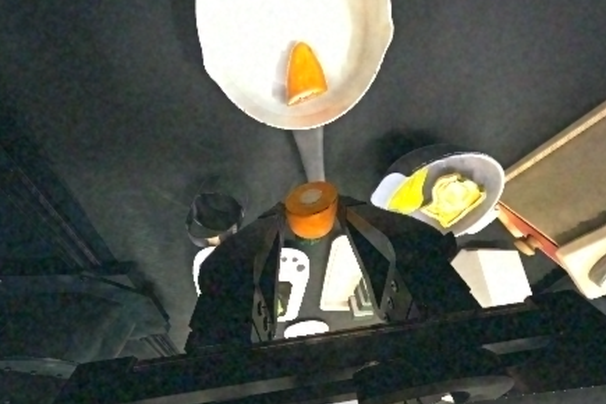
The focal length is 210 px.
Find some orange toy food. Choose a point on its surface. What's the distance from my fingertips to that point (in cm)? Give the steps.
Where the fingertips would meet: pixel (309, 202), depth ~ 15.1 cm
Orange toy food: pixel (305, 206), depth ~ 12.9 cm
Forward = object depth - fingertip depth = 12.9 - 15.1 = -2.2 cm
Right of the fingertips ~ -0.3 cm
Down from the fingertips ~ 0.2 cm
Total distance = sqrt(forward**2 + right**2 + down**2) = sqrt((-2.2)**2 + (-0.3)**2 + 0.2**2) = 2.2 cm
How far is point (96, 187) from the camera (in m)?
0.218
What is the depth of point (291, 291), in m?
0.317
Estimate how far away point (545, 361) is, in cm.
6.2
